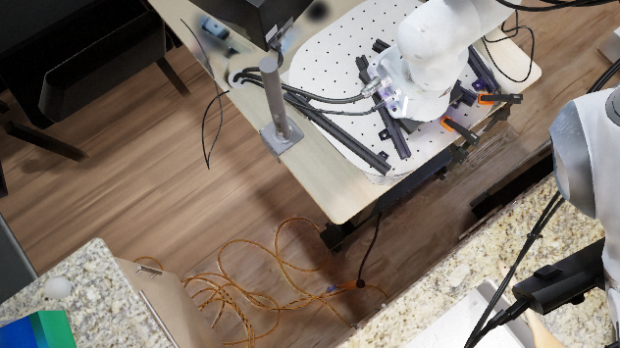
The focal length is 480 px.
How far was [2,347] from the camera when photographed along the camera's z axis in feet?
3.40

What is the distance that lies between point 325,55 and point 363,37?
0.12m

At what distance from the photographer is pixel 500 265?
1164 mm

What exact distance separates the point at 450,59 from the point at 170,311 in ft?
3.64

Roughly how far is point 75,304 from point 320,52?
88.8 centimetres

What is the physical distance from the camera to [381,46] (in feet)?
4.20

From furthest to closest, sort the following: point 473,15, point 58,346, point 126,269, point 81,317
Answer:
point 126,269 > point 81,317 > point 58,346 > point 473,15

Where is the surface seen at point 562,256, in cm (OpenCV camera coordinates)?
(61.6, 20.1, 118.3)

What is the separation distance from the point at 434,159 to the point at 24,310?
5.107 feet

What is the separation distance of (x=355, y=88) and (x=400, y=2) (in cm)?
29.6

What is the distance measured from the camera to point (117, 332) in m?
1.15

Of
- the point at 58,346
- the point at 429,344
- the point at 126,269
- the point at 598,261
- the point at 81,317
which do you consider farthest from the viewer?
the point at 126,269

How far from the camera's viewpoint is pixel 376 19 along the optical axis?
1333mm

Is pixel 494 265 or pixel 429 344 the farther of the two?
pixel 429 344

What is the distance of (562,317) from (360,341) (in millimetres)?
480

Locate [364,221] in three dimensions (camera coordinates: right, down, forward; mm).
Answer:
(223, 192, 1980)

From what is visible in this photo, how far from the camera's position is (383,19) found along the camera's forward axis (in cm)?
133.3

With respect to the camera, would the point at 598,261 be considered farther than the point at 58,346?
No

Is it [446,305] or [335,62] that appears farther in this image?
[335,62]

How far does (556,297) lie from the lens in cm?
41.8

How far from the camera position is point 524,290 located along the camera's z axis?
434mm

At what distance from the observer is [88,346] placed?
114.4 cm

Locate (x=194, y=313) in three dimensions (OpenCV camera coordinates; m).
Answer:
(-0.419, 0.506, 1.761)
